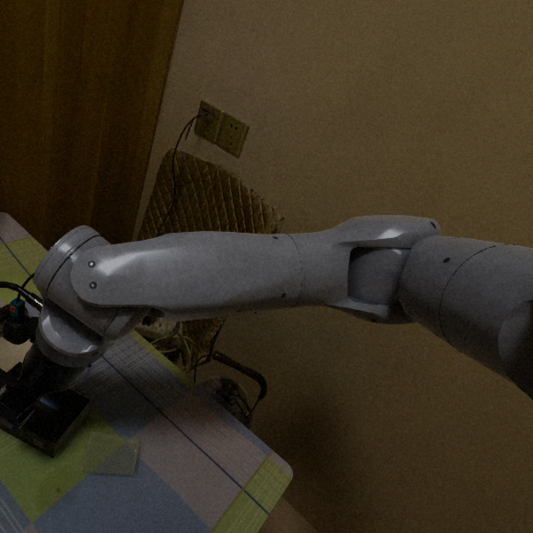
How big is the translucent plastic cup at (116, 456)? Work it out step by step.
Actual size ~ 7.0 cm
Edge pixels: (85, 450), (135, 460)
Apparent size = sqrt((135 - 85)**2 + (460 - 450)**2) = 51 px
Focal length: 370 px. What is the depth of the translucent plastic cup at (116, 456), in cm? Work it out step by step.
Depth = focal length * actual size / apparent size = 370 * 7.0 / 51 = 50.8 cm
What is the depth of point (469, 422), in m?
0.864
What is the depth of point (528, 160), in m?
0.658
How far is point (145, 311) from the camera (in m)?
0.347
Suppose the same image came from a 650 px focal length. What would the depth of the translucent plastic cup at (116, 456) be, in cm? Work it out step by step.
Depth = focal length * actual size / apparent size = 650 * 7.0 / 51 = 89.2 cm
